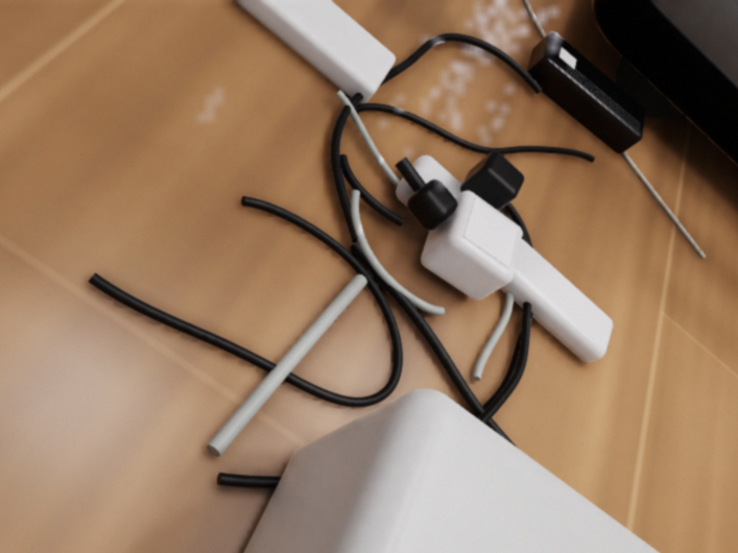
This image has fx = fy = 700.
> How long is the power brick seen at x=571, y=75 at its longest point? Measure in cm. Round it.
17
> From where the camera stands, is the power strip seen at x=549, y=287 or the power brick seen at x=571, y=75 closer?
power strip
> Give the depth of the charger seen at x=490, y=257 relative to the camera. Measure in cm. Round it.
57
